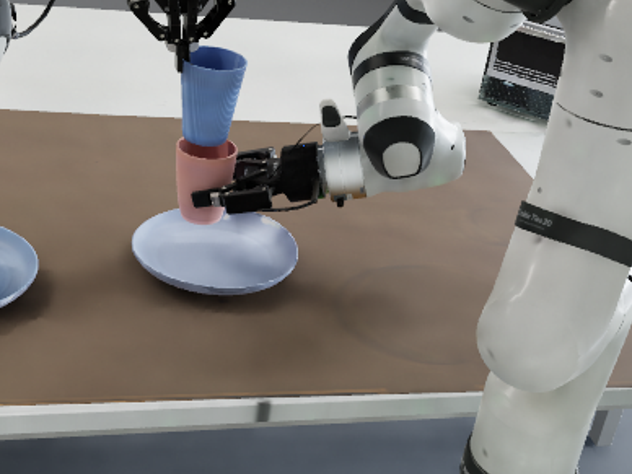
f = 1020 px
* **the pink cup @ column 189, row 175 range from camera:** 1.3 m
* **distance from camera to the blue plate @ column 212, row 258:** 1.4 m
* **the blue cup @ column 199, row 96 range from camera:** 1.2 m
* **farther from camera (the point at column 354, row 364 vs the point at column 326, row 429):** the point at column 326, row 429
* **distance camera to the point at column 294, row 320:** 1.3 m
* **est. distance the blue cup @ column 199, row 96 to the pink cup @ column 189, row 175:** 0.1 m
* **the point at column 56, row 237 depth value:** 1.4 m
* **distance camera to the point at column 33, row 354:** 1.2 m
